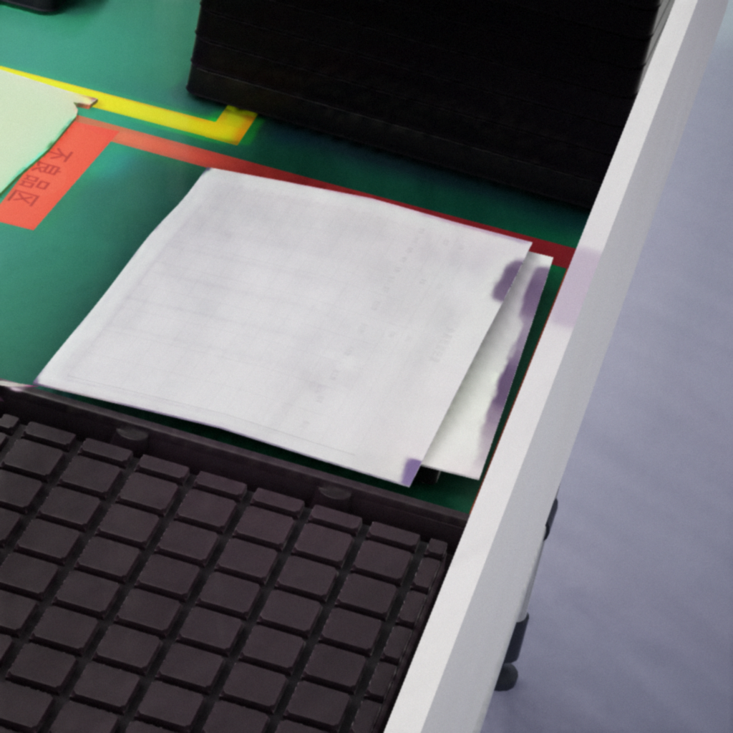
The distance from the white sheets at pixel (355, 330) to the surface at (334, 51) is 0.3 m.
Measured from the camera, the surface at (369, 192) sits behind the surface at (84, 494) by 0.4 m.
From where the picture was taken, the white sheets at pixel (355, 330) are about 1.6 m away.
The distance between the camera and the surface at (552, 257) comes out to 1.7 m.
